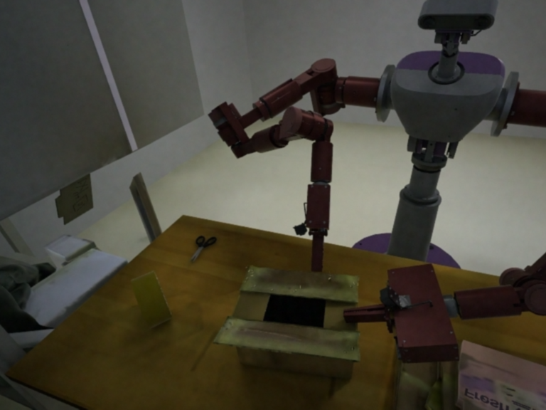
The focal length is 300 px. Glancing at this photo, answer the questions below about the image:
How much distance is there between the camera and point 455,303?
46.1 centimetres

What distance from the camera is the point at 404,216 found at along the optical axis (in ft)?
3.812

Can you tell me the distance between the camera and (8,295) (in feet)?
2.759

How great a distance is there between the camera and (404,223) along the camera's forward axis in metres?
1.177

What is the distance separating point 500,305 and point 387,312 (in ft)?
0.552

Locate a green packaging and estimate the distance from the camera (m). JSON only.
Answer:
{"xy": [432, 398], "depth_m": 0.508}

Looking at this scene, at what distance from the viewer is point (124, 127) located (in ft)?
2.910

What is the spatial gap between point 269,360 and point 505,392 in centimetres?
42.7

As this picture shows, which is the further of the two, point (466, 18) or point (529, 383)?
point (466, 18)

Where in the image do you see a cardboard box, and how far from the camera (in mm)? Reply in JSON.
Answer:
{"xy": [264, 312], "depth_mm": 572}

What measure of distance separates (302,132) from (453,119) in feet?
1.610

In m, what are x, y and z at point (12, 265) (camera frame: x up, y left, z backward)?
(-0.186, 0.795, -1.011)

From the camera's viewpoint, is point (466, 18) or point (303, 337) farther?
point (466, 18)

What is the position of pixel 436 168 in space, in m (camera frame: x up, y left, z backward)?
(0.131, -0.593, -1.020)

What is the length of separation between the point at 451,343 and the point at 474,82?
0.664 m

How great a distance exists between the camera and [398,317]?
0.470m

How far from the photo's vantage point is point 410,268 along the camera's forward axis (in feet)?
1.769

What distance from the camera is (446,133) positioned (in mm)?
860

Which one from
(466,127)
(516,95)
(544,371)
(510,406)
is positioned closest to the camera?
(510,406)
